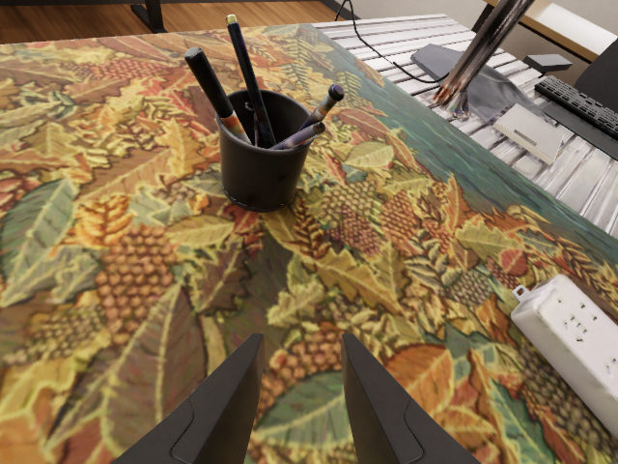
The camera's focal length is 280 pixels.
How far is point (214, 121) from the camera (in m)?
0.341
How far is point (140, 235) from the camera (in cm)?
23.8
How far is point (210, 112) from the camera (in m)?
0.348
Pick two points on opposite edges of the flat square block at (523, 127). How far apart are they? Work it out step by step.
Real size ≈ 10.7 cm
Opposite edges: (504, 114), (557, 150)
Size in the image = √((557 - 504)² + (150 - 114)²) = 64 px
